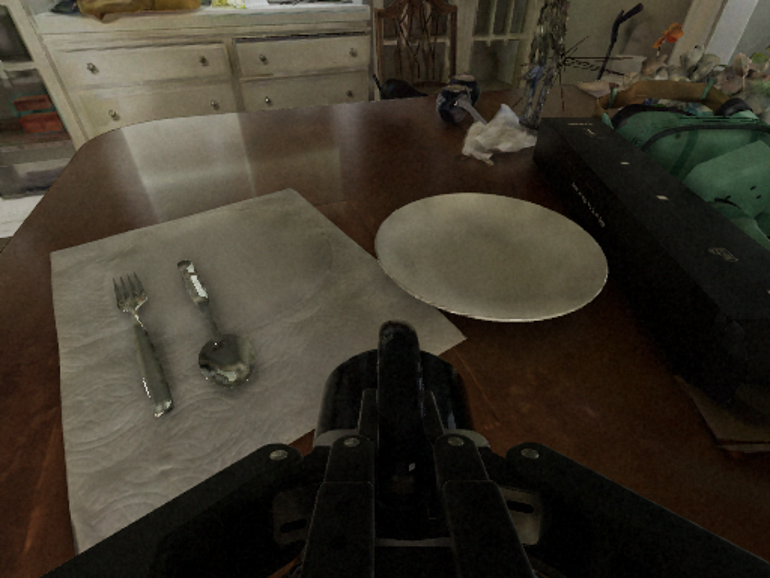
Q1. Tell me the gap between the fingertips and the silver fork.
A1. About 216 mm

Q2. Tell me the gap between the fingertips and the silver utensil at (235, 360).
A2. About 198 mm

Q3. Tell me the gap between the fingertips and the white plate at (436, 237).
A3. About 309 mm

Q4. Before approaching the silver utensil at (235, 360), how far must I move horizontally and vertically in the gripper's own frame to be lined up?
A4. Left 122 mm, down 30 mm

